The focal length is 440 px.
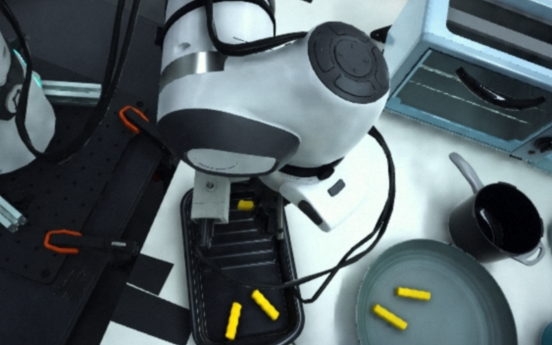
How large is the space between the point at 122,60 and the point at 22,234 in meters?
0.413

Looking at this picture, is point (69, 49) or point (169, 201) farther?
point (69, 49)

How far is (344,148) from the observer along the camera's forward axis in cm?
36.1

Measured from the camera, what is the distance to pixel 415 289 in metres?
0.686

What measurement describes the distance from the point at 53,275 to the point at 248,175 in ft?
1.170

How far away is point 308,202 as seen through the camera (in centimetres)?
43.1

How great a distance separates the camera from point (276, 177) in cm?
42.9

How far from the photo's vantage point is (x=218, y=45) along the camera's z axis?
0.311 m

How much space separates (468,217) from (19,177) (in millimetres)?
659

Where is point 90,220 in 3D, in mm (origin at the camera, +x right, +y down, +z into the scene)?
(-262, 67, 620)

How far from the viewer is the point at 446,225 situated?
75.1 centimetres

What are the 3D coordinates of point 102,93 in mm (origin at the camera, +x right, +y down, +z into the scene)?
(-116, -53, 293)

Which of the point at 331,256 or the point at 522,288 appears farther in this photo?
the point at 522,288

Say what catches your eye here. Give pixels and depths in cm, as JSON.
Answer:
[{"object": "yellow stick", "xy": [232, 331], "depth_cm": 59.7}, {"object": "black pot", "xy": [484, 228], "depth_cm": 76.1}]

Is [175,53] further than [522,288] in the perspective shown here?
No

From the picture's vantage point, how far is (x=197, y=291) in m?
0.598

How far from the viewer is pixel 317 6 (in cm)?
89.5

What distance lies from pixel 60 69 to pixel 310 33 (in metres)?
0.528
